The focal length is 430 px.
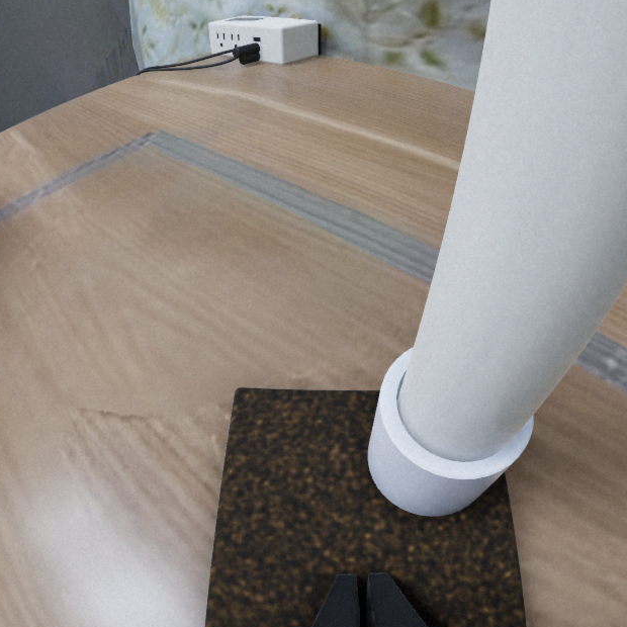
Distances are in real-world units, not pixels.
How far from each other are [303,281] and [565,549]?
135 millimetres

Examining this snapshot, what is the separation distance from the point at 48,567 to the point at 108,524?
0.025 m

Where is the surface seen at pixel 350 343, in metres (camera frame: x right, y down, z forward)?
(0.013, 0.011, 0.151)

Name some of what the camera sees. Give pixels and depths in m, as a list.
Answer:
- white tube (621, 118): 0.026 m
- white power strip (287, 47): 0.402 m

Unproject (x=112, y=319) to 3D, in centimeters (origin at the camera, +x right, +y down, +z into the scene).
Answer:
(-8.1, 0.3, 16.0)

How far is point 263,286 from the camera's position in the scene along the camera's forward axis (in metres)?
0.172

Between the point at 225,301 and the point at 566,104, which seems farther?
the point at 225,301

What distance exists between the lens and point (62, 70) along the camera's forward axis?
1.250m

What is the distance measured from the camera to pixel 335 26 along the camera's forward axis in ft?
1.352

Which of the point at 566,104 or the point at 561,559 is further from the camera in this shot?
the point at 561,559

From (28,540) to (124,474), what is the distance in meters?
0.040

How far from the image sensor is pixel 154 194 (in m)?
0.226

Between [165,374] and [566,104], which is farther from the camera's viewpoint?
[165,374]

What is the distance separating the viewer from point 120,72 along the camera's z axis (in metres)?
1.441

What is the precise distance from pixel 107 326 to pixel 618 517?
192 millimetres

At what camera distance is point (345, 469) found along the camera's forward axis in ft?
0.344

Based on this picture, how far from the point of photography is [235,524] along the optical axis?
0.095 m

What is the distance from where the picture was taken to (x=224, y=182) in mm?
231
